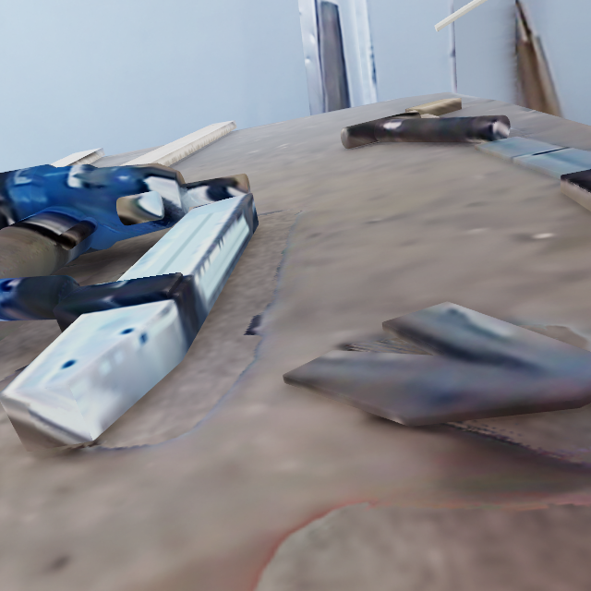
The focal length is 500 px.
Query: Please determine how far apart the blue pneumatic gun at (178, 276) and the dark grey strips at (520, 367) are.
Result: That's roughly 18.3 centimetres.
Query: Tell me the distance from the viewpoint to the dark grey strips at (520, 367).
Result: The dark grey strips at (520, 367) sits about 20.8 centimetres away.
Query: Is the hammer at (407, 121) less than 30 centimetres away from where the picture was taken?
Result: no
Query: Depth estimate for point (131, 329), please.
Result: Maybe 24.1 centimetres.
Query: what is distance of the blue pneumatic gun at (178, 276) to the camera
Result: Depth: 28.6 centimetres.
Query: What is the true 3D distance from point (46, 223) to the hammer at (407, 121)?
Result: Roughly 50.4 centimetres in a straight line.
